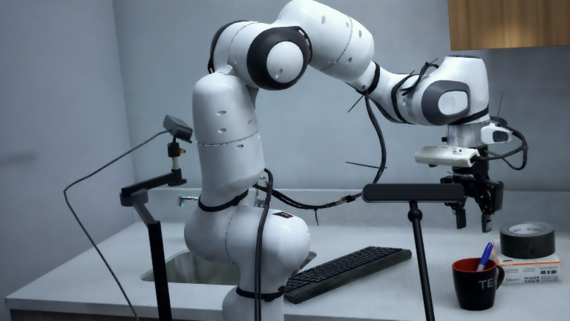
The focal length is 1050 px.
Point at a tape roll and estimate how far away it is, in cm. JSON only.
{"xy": [519, 233], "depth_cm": 231.1}
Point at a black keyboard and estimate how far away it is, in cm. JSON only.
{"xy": [299, 287], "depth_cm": 225.5}
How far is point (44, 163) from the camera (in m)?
2.877
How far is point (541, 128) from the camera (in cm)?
251.2
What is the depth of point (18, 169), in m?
2.852
